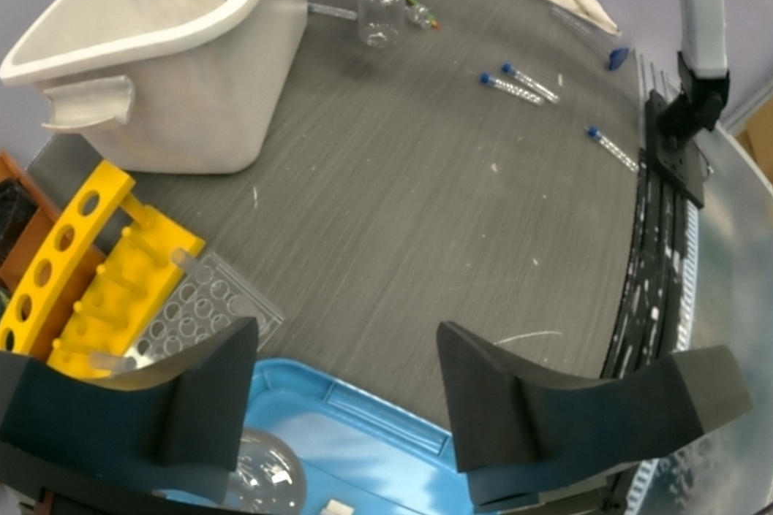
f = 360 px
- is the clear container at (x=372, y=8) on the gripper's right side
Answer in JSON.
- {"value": true}
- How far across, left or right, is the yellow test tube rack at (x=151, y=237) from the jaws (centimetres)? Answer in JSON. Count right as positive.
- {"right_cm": -17.9}
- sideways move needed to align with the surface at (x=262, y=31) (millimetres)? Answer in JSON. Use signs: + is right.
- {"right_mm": -69}
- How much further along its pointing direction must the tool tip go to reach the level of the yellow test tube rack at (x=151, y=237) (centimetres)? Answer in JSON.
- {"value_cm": 13.4}
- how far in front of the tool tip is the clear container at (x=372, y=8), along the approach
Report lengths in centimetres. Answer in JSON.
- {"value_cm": 27.3}
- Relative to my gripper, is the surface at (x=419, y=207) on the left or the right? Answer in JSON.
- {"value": "right"}
